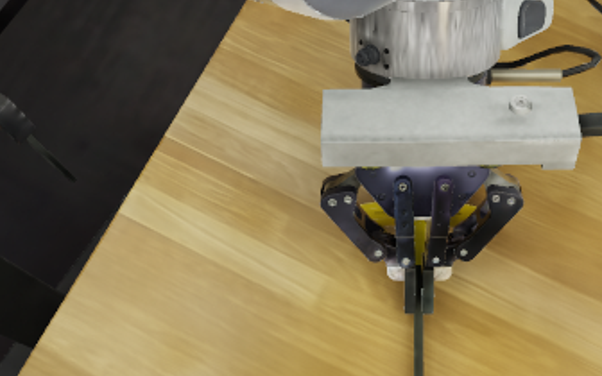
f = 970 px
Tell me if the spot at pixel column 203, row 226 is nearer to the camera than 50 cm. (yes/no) no
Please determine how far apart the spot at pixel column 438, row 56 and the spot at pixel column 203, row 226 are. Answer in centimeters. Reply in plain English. About 25.1 cm apart.
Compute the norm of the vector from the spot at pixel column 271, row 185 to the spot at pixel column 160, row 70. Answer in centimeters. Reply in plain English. Just about 90.7 cm.
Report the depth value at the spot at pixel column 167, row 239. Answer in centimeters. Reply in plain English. Roughly 70.3 cm.
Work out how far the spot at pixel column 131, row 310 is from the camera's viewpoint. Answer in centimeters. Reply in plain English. It's about 68.9 cm away.
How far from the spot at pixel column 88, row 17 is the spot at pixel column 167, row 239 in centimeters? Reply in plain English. About 99.6 cm apart.
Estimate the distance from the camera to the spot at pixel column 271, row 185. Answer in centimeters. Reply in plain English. The spot at pixel column 271, row 185 sits about 70.7 cm away.
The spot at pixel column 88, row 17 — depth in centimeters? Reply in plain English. I'd estimate 161.4 cm.
